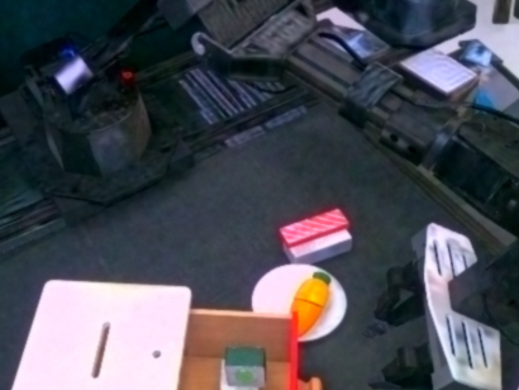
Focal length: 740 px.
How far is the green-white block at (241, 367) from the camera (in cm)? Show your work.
Actual size ≈ 3.9 cm
Endpoints: (224, 367), (265, 367)
Apparent size = 265 − 224 = 41 px
Distance from the camera = focal length × actual size / apparent size = 740 × 3.9 / 41 = 70.4 cm
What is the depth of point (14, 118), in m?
1.044
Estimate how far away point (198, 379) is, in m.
0.751
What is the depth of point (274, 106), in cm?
101.6
